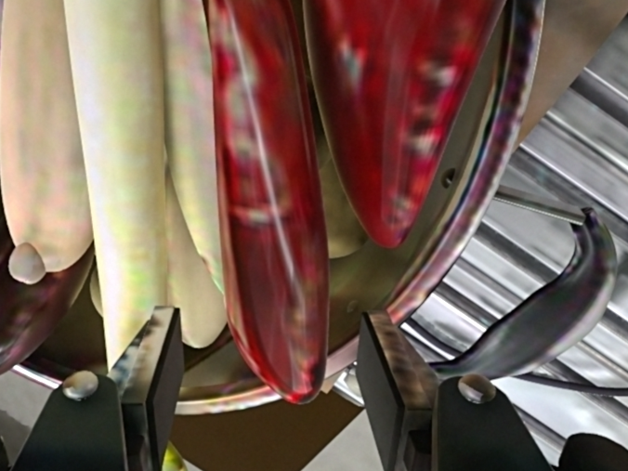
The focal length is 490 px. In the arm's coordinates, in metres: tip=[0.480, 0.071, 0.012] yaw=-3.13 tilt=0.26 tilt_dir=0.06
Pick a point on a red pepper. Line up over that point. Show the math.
Red pepper: pixel (245, 58)
Going straight down, the gripper lands at: (277, 318)
Error right in the image ≈ -0.009 m
Error up in the image ≈ 0.067 m
Image right, in the arm's axes = (cos(yaw), sin(yaw)) = (cos(-3.13), sin(-3.13)) = (-1.000, -0.012)
Image up, in the arm's axes = (-sin(yaw), cos(yaw)) = (0.012, -1.000)
Move = error right · image right + error up · image up = -0.009 · (-1.000, -0.012) + 0.067 · (0.012, -1.000) = (0.010, -0.067) m
Goal = tip + move = (0.480, 0.071) + (0.010, -0.067) = (0.490, 0.004) m
Length of the move = √(0.010² + (-0.067)²) = 0.068 m
Lined up to begin with (within 0.02 m)? 0.068 ≥ 0.02, so no
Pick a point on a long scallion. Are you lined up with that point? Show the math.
Long scallion: pixel (141, 77)
Going straight down, the gripper lands at: (277, 318)
Error right in the image ≈ -0.032 m
Error up in the image ≈ 0.062 m
Image right, in the arm's axes = (cos(yaw), sin(yaw)) = (cos(-3.13), sin(-3.13)) = (-1.000, -0.012)
Image up, in the arm's axes = (-sin(yaw), cos(yaw)) = (0.012, -1.000)
Move = error right · image right + error up · image up = -0.032 · (-1.000, -0.012) + 0.062 · (0.012, -1.000) = (0.033, -0.062) m
Goal = tip + move = (0.480, 0.071) + (0.033, -0.062) = (0.513, 0.009) m
Length of the move = √(0.033² + (-0.062)²) = 0.070 m
Lined up (within 0.02 m)? 0.070 ≥ 0.02, so no
